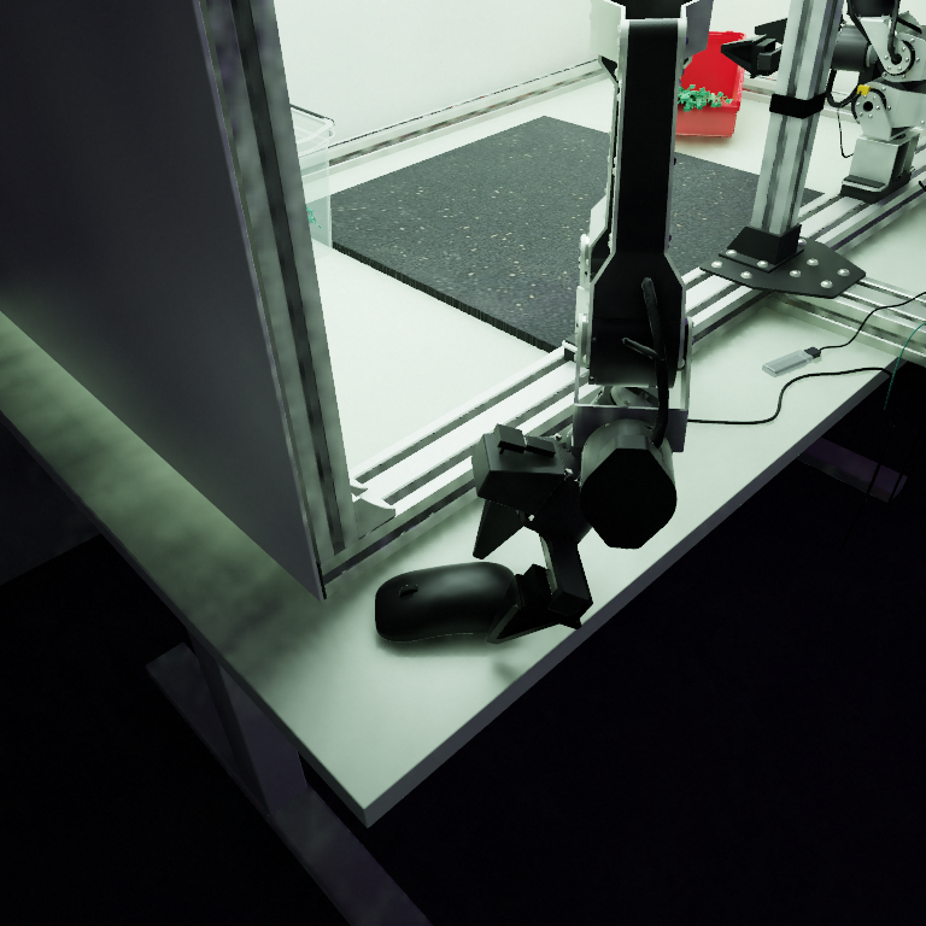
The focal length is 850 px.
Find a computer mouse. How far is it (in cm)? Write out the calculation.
Pixel: (432, 588)
Edges: (440, 565), (449, 635)
Span in pixels = sqrt((449 - 440)^2 + (635 - 565)^2) = 71 px
True span: about 5.7 cm
Depth = focal length * true span / span in pixels = 850 * 5.7 / 71 = 68.2 cm
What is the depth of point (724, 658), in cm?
154.7
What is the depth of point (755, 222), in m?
1.023
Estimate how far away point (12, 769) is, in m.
1.424
